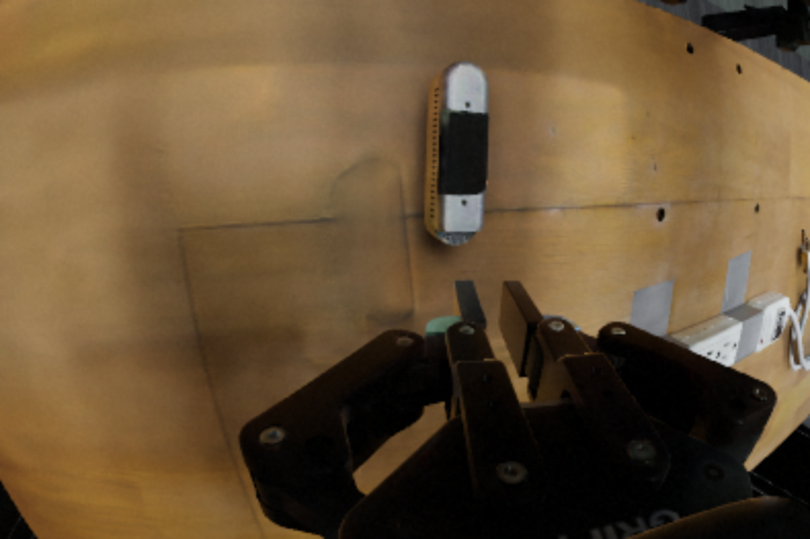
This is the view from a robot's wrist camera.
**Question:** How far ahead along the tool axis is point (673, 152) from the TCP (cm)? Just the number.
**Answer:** 10.4

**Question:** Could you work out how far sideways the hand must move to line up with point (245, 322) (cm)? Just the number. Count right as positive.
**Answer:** -11.4

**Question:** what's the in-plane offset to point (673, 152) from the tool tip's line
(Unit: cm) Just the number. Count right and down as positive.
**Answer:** (+15.7, -5.7)

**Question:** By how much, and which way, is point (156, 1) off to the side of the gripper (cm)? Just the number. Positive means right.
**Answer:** -15.7

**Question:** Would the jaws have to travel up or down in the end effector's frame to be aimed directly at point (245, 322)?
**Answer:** down

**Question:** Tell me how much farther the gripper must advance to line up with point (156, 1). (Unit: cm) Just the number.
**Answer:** 3.1

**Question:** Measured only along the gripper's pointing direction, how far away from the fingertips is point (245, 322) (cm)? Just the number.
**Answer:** 2.5

